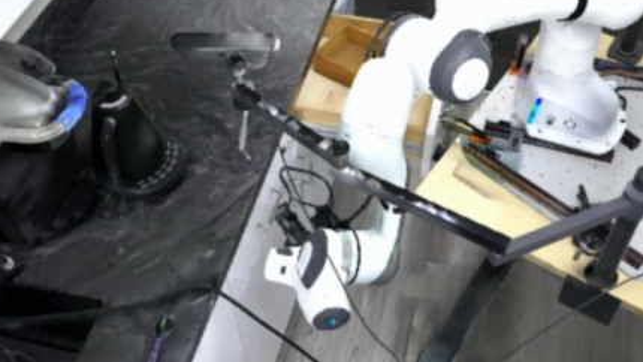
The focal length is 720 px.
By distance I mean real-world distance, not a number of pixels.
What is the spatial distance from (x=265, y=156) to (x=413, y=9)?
191.9 cm

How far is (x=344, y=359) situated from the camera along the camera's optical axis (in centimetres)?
214.7

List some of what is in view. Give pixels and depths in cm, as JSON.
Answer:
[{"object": "black gooseneck kettle", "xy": [115, 147], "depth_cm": 138.7}, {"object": "utensil", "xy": [169, 317], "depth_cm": 127.1}, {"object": "dark grey box", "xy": [20, 359], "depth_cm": 119.4}]

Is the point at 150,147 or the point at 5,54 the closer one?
the point at 5,54

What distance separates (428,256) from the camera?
7.784 feet

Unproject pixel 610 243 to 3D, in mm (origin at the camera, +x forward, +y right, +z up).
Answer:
(1197, 484, -104)

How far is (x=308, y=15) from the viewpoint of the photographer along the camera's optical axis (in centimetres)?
181.9

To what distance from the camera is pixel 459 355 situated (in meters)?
2.146

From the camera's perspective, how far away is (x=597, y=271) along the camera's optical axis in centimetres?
126.5

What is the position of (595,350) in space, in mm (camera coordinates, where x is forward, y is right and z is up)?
(2143, 820, -507)

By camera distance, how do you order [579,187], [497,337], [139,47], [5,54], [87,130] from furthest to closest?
[497,337] → [139,47] → [87,130] → [579,187] → [5,54]

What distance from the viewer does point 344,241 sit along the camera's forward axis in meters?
1.268

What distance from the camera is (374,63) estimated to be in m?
1.146

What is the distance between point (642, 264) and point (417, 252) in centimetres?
115.1

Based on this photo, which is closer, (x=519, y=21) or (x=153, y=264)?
(x=519, y=21)

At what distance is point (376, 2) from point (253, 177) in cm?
198.8

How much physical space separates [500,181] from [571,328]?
985mm

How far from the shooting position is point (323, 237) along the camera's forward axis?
1.265 m
